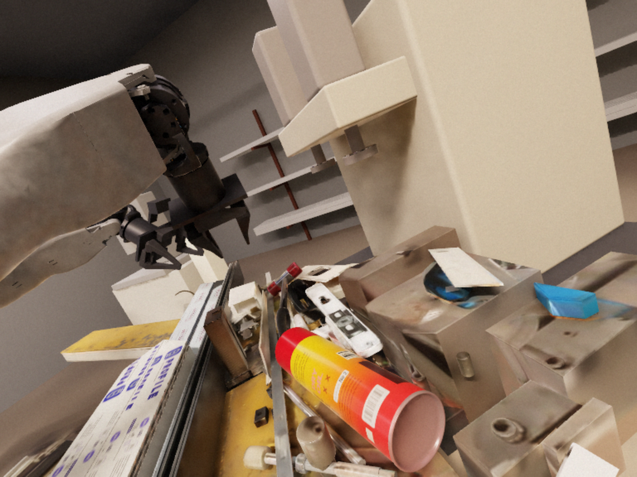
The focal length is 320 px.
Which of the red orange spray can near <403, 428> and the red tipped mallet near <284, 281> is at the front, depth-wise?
red orange spray can

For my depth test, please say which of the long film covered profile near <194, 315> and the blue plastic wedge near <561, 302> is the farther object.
long film covered profile

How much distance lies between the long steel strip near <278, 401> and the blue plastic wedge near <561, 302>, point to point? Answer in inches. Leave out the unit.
12.5

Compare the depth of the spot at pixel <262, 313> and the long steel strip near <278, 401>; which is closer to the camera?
long steel strip near <278, 401>

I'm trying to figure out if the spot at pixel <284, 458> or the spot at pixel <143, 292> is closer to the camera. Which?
spot at pixel <284, 458>

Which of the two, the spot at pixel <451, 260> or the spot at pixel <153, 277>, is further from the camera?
spot at pixel <153, 277>

